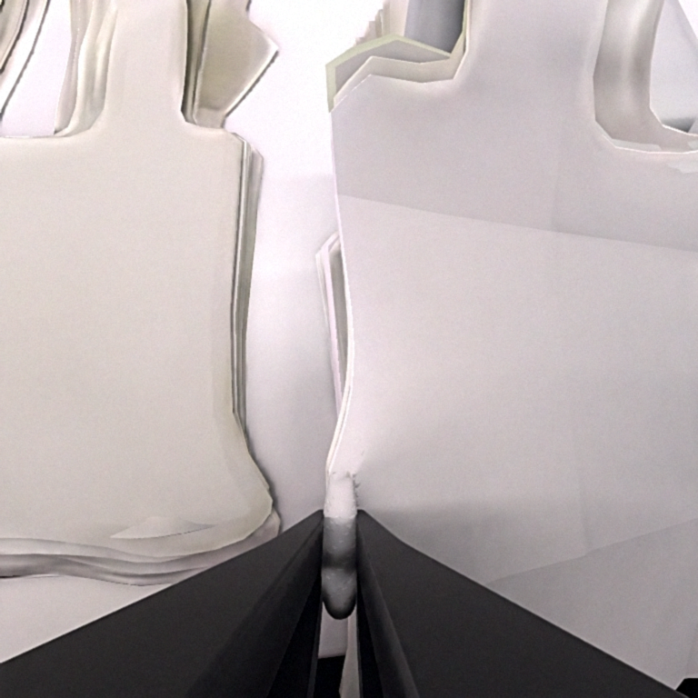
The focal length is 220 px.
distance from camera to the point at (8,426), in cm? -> approx. 17.9 cm
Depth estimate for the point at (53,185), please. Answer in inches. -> approx. 8.0 in
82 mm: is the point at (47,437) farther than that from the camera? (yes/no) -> yes
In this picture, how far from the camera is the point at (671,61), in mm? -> approx. 209 mm
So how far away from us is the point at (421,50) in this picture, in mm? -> approx. 96 mm
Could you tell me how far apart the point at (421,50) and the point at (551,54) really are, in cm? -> approx. 7.0 cm
